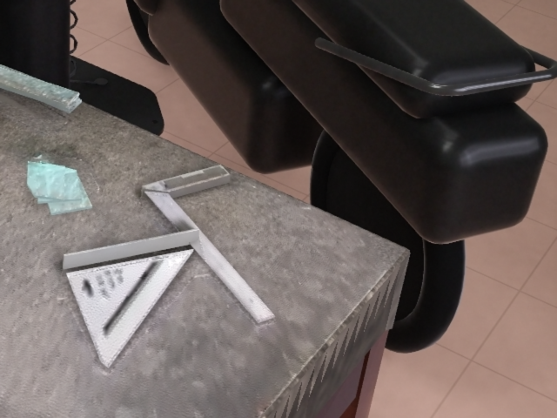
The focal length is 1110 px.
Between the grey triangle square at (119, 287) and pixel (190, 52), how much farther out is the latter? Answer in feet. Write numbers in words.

four feet

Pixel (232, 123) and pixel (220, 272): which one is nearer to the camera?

pixel (220, 272)

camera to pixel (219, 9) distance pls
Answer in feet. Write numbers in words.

nine feet

